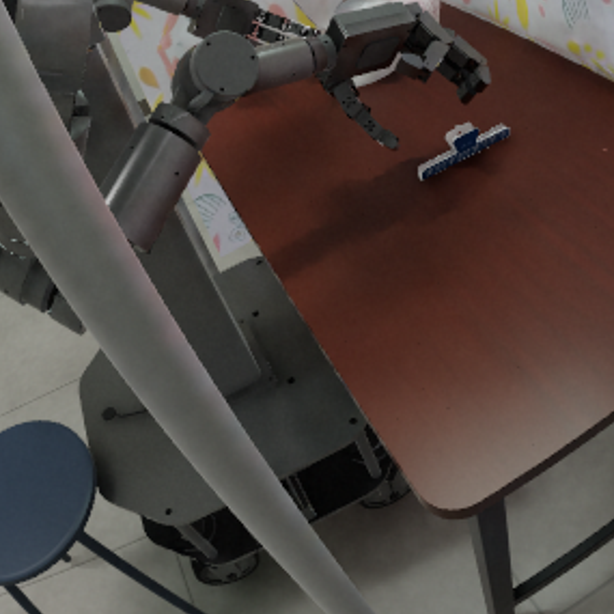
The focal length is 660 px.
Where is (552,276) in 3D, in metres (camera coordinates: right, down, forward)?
(0.268, -0.028, 0.690)

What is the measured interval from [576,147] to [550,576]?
2.243 ft

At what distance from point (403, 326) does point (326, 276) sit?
13.2cm

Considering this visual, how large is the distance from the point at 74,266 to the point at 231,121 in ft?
3.395

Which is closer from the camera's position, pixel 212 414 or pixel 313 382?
pixel 212 414

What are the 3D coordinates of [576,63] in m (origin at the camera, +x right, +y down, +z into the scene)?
(0.442, -0.387, 0.963)

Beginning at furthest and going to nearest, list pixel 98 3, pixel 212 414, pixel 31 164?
pixel 98 3, pixel 212 414, pixel 31 164

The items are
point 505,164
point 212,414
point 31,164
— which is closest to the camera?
point 31,164

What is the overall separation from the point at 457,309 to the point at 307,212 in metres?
0.283

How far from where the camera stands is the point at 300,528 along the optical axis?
0.266 meters

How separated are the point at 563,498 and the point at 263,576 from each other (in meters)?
0.632

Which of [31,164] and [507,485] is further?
[507,485]

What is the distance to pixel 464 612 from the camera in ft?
3.785

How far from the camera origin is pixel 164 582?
136.6 centimetres

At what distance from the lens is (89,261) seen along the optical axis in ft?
0.495

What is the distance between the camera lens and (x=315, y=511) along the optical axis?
1134 mm

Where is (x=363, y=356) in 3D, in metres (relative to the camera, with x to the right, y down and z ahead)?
(0.059, 0.053, 0.696)

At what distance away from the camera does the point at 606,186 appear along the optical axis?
757 millimetres

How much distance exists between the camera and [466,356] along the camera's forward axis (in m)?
0.656

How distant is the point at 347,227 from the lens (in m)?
0.845

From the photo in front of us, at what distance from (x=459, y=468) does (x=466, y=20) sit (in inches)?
36.78

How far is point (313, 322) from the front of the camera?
0.750m

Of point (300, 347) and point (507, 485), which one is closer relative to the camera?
point (507, 485)
